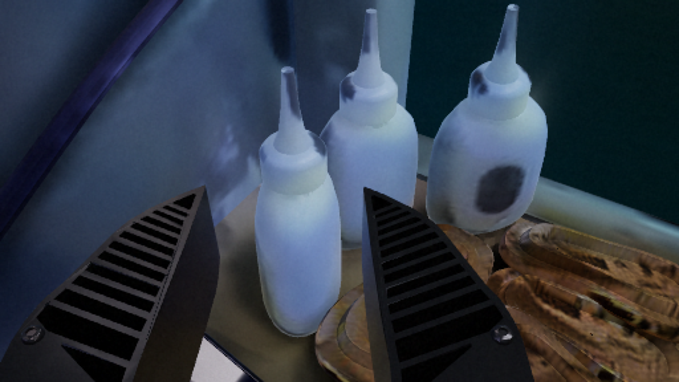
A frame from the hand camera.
Q: Measure how far the cable at [135, 39] and the white bottle at [299, 264] are from each other.
A: around 3.3 inches
Q: What's the depth to the sole at [639, 276]?
A: around 8.8 inches
Q: Range to the white bottle at [299, 264]?
A: around 7.4 inches
Q: Find the depth of the point at [106, 308].
A: around 4.2 inches
Q: How long would a straight line from the point at [464, 59] to the sole at [639, 276] be?
A: around 7.6 inches
Q: What's the range from the camera to the cable at [135, 39]?
A: around 6.8 inches
